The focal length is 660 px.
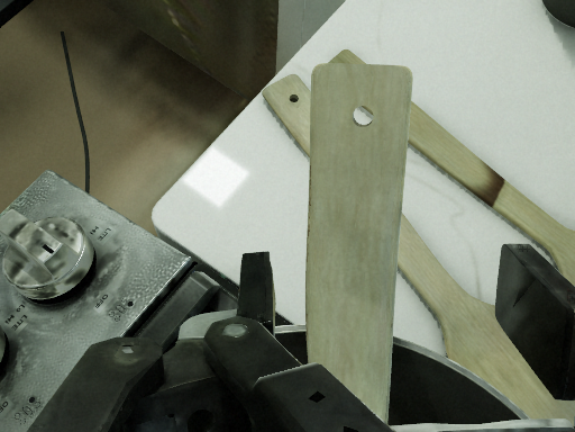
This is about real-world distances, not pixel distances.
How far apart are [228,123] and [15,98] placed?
1.612 feet

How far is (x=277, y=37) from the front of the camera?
3.729 feet

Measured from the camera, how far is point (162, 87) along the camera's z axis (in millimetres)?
1543

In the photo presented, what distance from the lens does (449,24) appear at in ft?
1.58

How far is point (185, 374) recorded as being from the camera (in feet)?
0.38

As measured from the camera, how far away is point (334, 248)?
0.20m

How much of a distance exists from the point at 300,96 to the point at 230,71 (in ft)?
3.05

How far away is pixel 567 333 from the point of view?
134 millimetres

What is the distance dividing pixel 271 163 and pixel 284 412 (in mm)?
343

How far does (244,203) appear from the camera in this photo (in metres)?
0.42

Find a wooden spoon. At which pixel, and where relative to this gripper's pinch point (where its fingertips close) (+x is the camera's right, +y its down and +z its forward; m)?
(440,142), offset (0.076, -0.064, 0.261)

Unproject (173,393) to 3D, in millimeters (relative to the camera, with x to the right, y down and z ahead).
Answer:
(-20, 30, 114)

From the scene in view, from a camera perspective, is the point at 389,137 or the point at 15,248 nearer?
the point at 389,137

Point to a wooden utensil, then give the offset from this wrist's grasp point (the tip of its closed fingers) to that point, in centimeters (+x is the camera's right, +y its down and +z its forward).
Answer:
(345, 206), offset (-0.7, -1.9, 2.3)

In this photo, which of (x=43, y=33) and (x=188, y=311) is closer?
(x=188, y=311)

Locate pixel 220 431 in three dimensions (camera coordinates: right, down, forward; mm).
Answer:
(-12, 39, 119)

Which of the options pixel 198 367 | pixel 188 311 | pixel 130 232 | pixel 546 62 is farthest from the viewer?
pixel 546 62

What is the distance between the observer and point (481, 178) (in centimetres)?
42.4

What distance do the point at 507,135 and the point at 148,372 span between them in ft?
1.26

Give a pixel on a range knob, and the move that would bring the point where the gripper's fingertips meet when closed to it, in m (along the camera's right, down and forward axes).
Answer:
[37, 273], offset (-0.165, 0.017, 0.199)
